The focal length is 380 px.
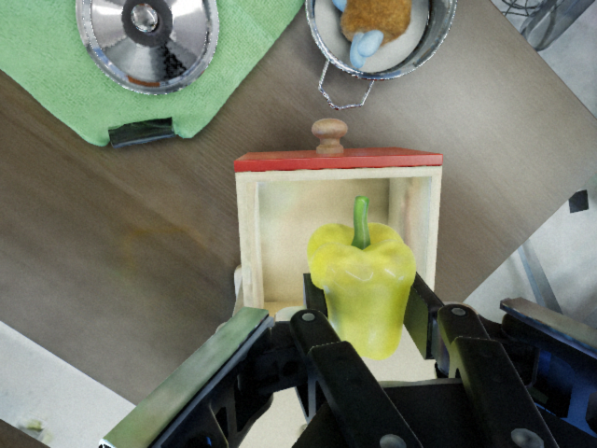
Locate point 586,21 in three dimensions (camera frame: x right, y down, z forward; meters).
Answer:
(0.705, -0.495, 0.923)

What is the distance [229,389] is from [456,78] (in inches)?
11.04

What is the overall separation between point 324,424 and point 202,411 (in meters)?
0.027

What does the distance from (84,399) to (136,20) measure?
4.123 feet

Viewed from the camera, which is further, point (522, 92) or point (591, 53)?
point (591, 53)

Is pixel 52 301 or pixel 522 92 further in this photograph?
pixel 52 301

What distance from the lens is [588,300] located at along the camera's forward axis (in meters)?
1.120

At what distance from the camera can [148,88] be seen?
27.4 cm

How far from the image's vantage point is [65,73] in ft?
0.899

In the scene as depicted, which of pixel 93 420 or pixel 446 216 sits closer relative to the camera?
pixel 446 216

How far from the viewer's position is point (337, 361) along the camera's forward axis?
0.094 meters

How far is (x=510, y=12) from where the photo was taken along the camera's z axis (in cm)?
90.9

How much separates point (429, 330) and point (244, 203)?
11.6cm

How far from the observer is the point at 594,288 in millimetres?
1111

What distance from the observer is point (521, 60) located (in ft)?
0.937

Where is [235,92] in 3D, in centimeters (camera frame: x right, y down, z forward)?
(-4.7, -9.9, 28.4)

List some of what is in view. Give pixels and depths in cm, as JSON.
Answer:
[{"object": "yellow bell pepper", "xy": [360, 269], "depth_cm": 14.4}, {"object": "green cloth", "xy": [62, 81], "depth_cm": 27.5}]

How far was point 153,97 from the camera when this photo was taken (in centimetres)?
28.1
